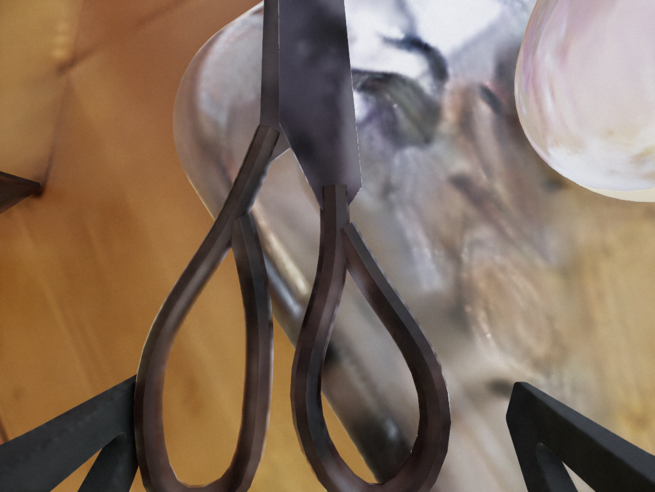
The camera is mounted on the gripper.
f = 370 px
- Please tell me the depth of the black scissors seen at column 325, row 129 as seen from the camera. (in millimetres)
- 96 millimeters
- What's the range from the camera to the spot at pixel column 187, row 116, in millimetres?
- 106 millimeters
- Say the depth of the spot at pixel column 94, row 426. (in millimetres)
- 79 millimeters
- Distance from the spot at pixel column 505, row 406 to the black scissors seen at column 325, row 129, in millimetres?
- 123 millimeters
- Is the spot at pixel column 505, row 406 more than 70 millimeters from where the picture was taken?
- Yes
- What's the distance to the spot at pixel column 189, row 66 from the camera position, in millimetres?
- 109 millimeters
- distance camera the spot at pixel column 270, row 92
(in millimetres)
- 100 millimeters
